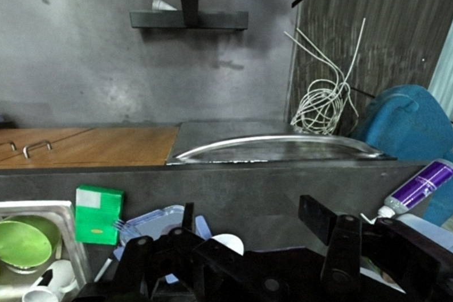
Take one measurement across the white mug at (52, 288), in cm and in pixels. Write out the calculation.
Physical size ≈ 8.7 cm
Opposite edges: (40, 276), (62, 298)
Size in pixels = sqrt((62 - 40)^2 + (298 - 276)^2) = 31 px
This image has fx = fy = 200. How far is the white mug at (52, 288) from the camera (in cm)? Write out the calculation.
Depth = focal length * physical size / size in pixels = 200 * 8.7 / 31 = 56.1 cm
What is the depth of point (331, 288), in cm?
6.7
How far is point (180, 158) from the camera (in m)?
0.482
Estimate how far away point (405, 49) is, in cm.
120.7
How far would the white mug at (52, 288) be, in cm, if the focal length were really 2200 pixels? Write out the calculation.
Depth = focal length * physical size / size in pixels = 2200 * 8.7 / 31 = 617.4 cm
